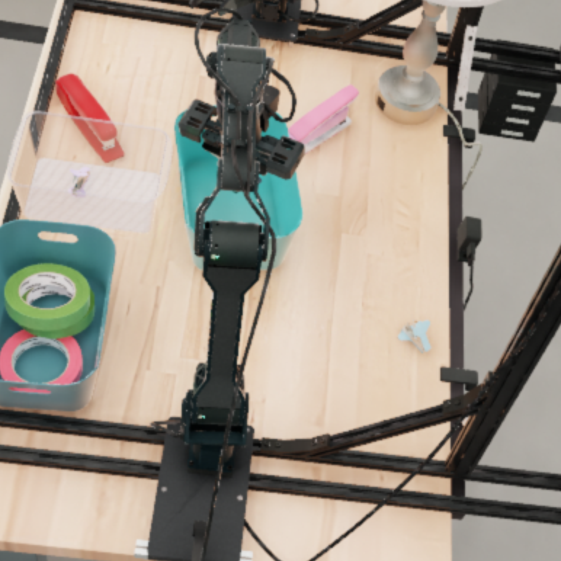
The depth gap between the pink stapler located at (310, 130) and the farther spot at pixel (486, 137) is 1.28 m.
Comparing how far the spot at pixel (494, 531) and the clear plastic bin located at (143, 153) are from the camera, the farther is the spot at pixel (494, 531).
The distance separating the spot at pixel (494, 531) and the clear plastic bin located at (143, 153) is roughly 1.26 m.
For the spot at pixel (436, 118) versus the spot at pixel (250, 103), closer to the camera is the spot at pixel (250, 103).
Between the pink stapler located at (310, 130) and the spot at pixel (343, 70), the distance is 0.23 m.
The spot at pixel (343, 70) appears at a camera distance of 2.05 m.
